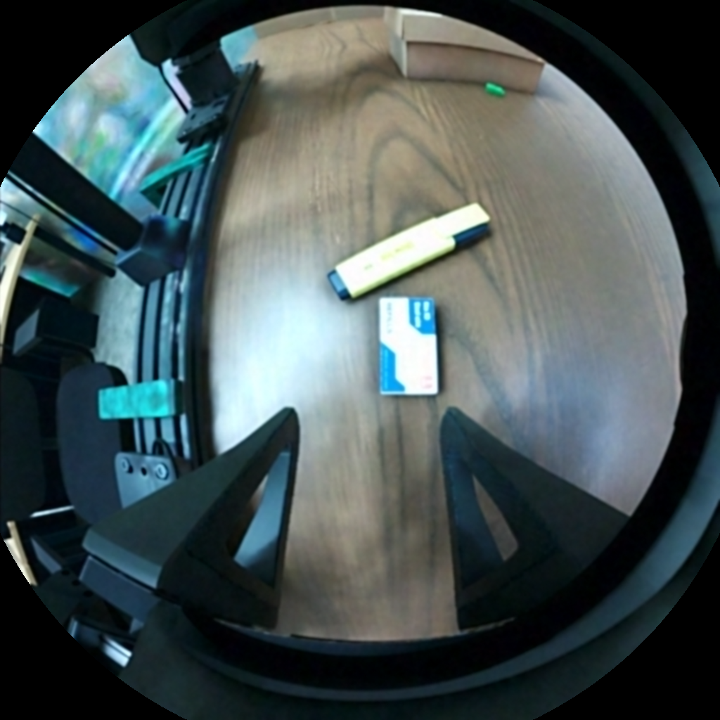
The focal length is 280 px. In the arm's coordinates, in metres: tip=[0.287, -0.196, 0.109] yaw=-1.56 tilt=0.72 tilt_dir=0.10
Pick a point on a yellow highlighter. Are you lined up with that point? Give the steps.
Yellow highlighter: pixel (373, 266)
Going straight down, the gripper lands at: (376, 414)
Offset right in the picture: about -0.001 m
Offset up in the picture: about 0.086 m
Picture right, in the arm's axes = (cos(yaw), sin(yaw)) = (cos(-1.56), sin(-1.56)) = (0.011, -1.000)
Picture up, in the arm's axes = (-sin(yaw), cos(yaw)) = (1.000, 0.011)
Move = offset right * picture right + offset up * picture up = -0.001 * (0.011, -1.000) + 0.086 * (1.000, 0.011) = (0.086, 0.002) m
New position = tip + move = (0.287, -0.196) + (0.086, 0.002) = (0.373, -0.194) m
Length of the move = sqrt(0.086^2 + 0.002^2) = 0.086 m
Lined up (within 0.02 m)? 0.086 >= 0.02, so no
